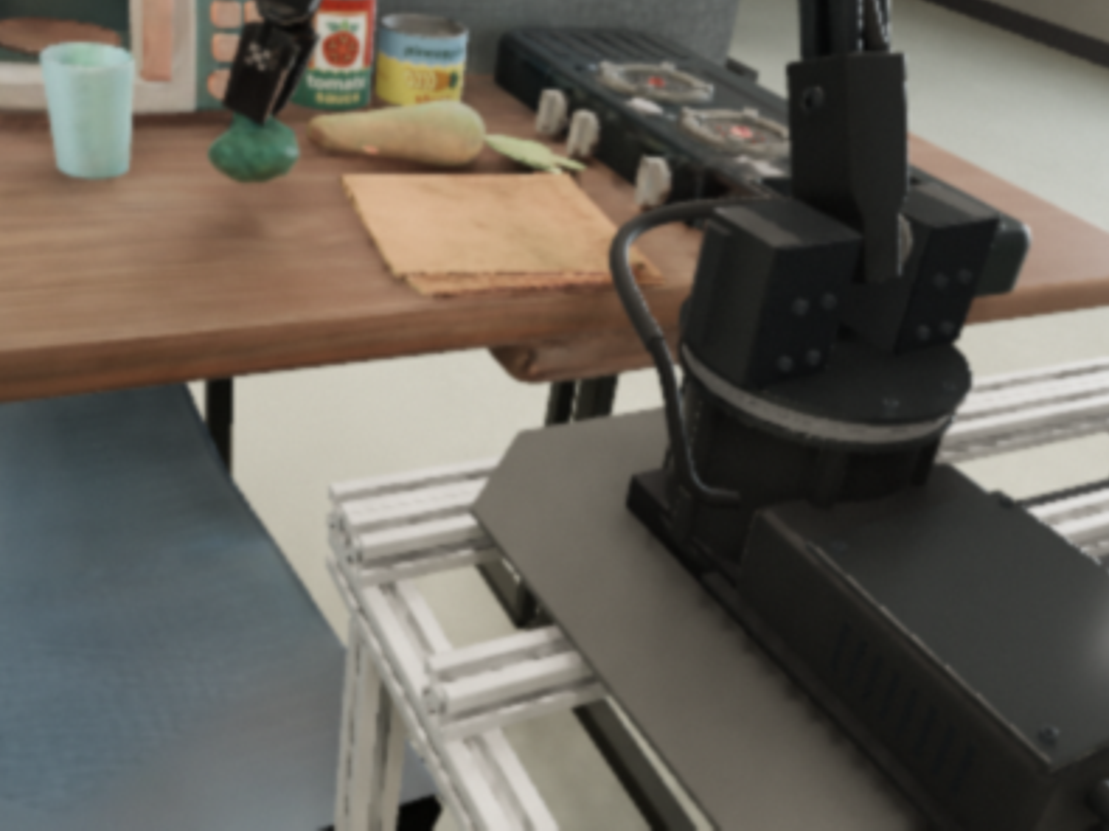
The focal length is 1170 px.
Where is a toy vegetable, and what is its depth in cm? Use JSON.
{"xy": [414, 124], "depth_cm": 77.6}
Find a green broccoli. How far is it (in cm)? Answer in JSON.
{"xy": [242, 147], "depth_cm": 63.6}
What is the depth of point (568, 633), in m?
0.371
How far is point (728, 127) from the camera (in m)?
0.822
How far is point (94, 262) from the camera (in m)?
0.596
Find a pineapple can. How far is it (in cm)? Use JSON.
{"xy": [422, 74], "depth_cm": 88.5}
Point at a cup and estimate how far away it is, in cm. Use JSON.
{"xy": [105, 71], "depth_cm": 65.5}
